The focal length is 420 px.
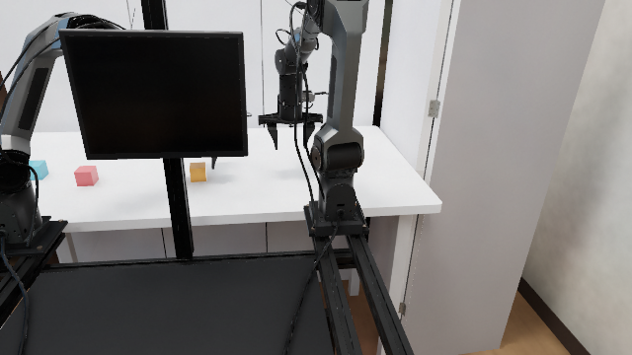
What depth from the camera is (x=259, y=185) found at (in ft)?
3.630

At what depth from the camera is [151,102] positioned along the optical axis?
634mm

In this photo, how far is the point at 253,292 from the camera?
73.1 centimetres

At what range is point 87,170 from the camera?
1.069 meters

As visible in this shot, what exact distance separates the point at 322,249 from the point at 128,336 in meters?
0.355

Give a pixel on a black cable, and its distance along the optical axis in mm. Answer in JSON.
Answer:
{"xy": [287, 343], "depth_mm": 623}

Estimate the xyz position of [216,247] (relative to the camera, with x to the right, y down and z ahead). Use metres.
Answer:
(-0.405, 0.284, 1.729)

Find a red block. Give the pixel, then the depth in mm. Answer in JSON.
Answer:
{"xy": [81, 174], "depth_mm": 1059}

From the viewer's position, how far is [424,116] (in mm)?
1155

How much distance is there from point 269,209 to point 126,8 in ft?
2.618

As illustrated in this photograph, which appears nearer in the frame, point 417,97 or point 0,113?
point 0,113

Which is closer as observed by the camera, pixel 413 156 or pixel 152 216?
pixel 152 216

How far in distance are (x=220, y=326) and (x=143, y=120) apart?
0.339 m

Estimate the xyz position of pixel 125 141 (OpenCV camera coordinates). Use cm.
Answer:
(-29.4, -5.6, 65.5)

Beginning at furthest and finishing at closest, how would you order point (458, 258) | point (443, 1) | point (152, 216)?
point (458, 258) → point (443, 1) → point (152, 216)

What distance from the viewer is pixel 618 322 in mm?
1368

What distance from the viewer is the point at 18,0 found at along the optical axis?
1.228 metres

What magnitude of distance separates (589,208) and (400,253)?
761 mm

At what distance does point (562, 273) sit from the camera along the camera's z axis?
63.71 inches
